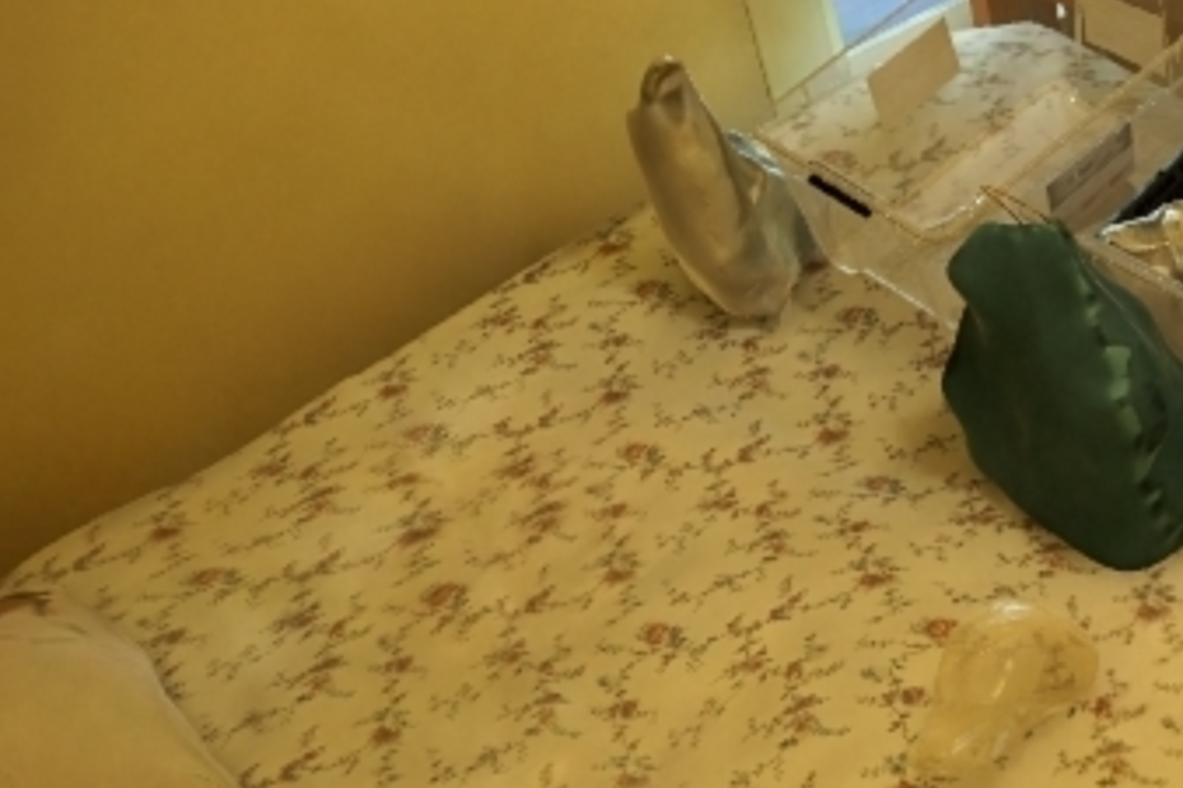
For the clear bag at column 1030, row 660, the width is 0.5 feet.
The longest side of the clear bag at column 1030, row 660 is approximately 0.7 feet.
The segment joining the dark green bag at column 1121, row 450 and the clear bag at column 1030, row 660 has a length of 0.8 feet.
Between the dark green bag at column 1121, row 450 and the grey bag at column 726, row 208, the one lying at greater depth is the grey bag.
